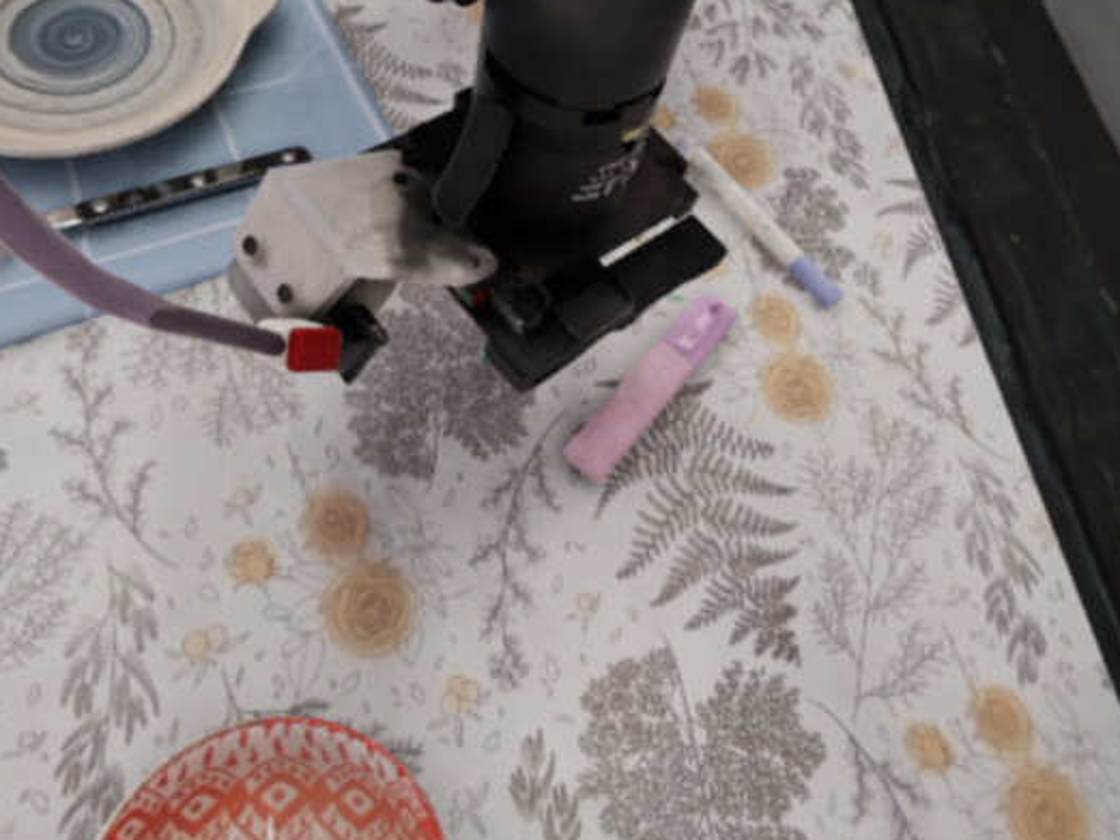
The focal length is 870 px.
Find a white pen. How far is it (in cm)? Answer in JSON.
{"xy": [770, 230], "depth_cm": 47.6}
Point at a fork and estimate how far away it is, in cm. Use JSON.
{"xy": [130, 207], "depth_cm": 42.7}
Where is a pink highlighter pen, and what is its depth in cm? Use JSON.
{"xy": [605, 432], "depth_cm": 40.7}
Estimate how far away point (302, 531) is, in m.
0.384
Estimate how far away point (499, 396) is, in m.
0.424
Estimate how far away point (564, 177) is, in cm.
26.6
